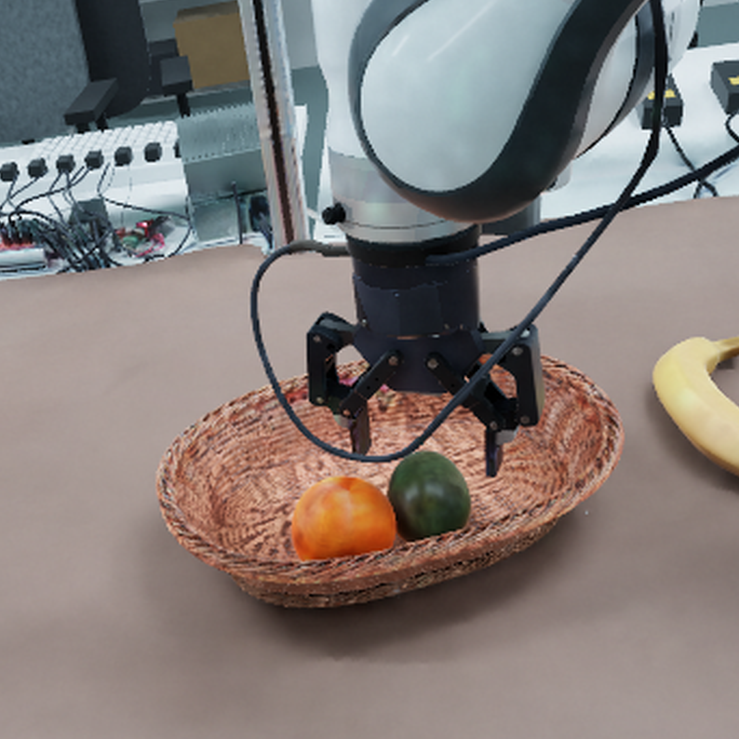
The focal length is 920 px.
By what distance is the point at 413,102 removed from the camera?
36.0 cm

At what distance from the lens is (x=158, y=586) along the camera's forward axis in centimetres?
67.1

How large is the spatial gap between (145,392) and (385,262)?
1.529ft

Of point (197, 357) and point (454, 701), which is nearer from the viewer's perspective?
point (454, 701)

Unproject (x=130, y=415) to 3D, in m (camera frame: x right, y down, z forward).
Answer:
(-0.235, 0.045, 0.883)

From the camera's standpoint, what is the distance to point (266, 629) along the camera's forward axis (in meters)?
0.625

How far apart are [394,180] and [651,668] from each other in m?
0.364

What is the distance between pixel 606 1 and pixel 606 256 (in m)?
0.768

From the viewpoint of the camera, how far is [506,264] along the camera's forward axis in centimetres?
108.1

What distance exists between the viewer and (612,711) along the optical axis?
1.803 ft

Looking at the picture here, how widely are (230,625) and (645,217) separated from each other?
29.51 inches

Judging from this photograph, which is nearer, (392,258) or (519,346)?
(392,258)

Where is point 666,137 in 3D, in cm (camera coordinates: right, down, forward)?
(40.0, -31.1, 137.7)

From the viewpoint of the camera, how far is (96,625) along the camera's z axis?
640mm

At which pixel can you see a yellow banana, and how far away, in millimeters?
(694, 400), 754 millimeters

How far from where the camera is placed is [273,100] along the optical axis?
1047 millimetres

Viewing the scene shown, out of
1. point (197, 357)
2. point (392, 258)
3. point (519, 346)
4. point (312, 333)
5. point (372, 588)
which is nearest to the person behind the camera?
point (392, 258)

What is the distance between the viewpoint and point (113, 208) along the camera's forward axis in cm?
139.9
